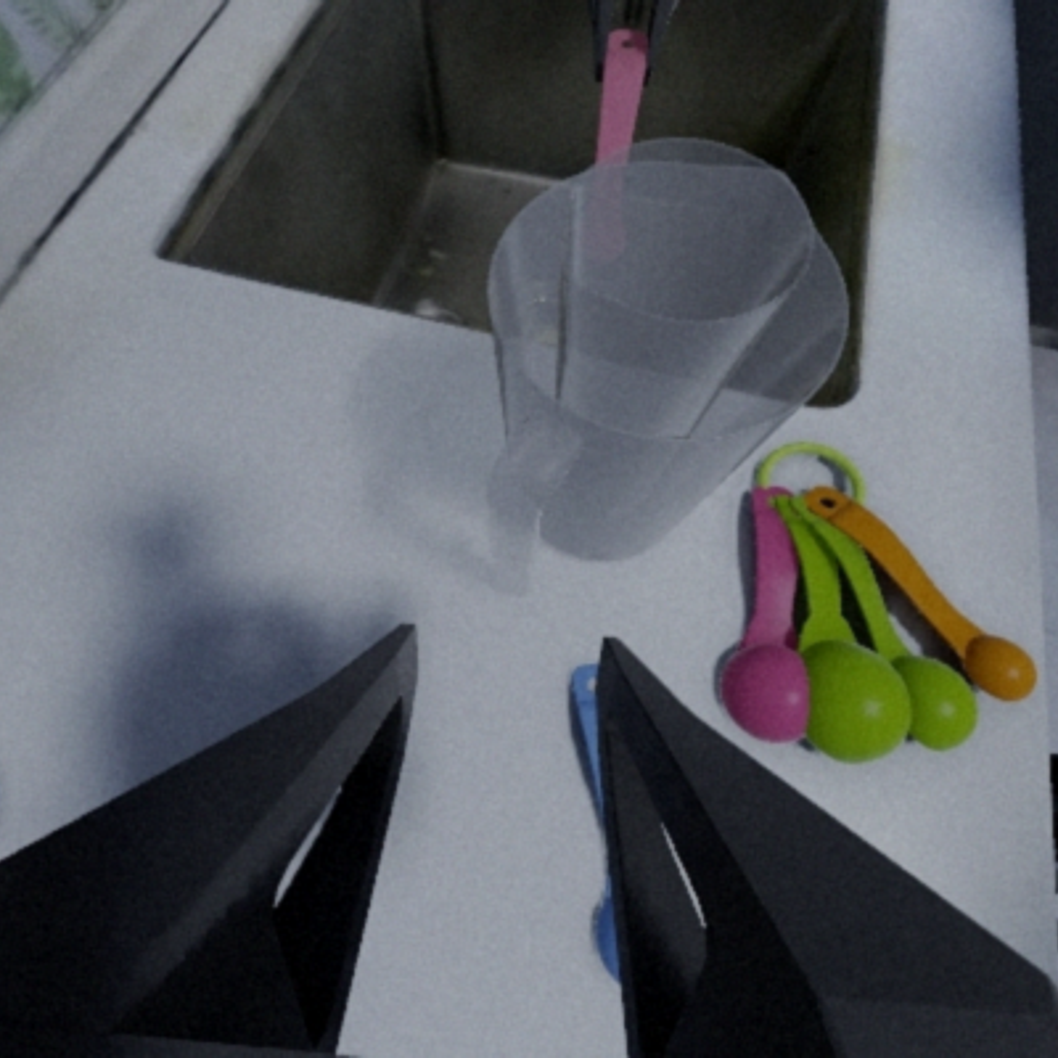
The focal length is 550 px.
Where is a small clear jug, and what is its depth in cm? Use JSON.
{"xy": [630, 271], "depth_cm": 17.2}
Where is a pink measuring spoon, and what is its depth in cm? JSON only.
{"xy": [612, 109], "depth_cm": 23.5}
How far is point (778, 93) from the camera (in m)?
0.490
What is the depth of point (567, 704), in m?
0.222
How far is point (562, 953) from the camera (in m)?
0.193
